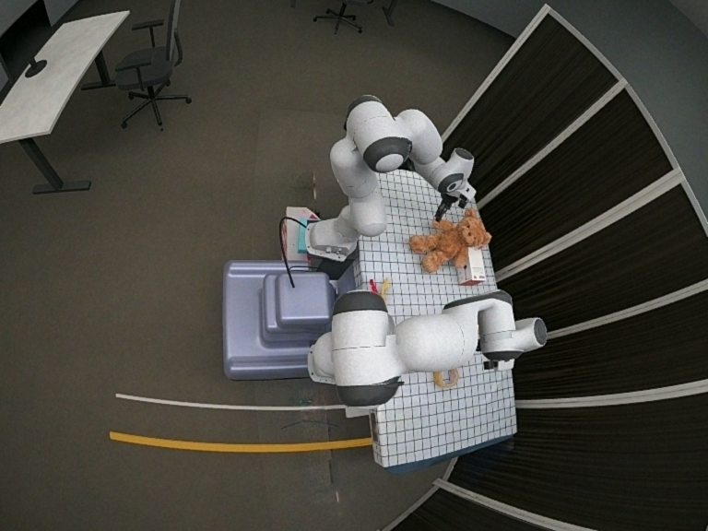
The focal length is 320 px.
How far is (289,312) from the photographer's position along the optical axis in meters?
1.140

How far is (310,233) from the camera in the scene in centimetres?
128.4

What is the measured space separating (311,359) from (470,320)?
0.700m

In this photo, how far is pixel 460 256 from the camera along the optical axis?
4.459 ft

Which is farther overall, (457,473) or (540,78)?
(457,473)

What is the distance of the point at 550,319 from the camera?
5.868ft

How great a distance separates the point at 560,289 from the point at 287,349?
1.563 metres

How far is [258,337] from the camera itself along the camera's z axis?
4.692 ft

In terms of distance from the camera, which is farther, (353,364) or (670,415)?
(670,415)

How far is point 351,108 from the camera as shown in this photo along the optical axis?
2.334 ft

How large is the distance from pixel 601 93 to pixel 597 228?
0.675 meters

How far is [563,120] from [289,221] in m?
1.613

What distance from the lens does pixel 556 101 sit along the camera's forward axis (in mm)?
1249

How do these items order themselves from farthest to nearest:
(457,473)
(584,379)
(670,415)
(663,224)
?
(457,473) > (584,379) > (663,224) > (670,415)

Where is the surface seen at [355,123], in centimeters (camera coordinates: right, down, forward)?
(0.3, -33.7, 70.0)

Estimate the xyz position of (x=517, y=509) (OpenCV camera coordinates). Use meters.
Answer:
(0.794, 1.182, 1.070)

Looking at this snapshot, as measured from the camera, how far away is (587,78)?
3.431ft
